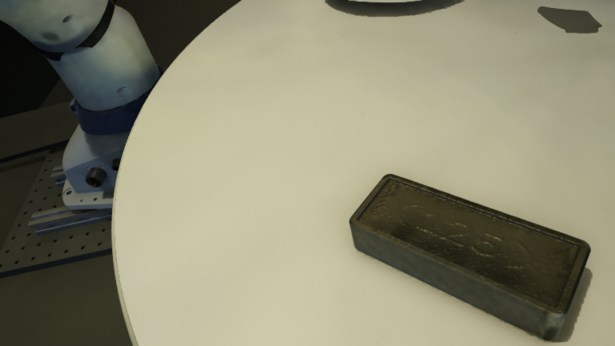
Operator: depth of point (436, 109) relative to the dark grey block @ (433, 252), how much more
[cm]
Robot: 13.2 cm
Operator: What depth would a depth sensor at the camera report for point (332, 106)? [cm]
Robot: 41.5 cm
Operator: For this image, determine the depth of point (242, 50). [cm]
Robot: 53.7 cm
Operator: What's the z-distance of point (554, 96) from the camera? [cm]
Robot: 36.2 cm
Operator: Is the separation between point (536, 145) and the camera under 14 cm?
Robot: No
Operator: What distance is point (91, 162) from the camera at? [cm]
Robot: 59.2 cm
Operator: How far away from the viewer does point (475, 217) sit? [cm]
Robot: 26.0 cm
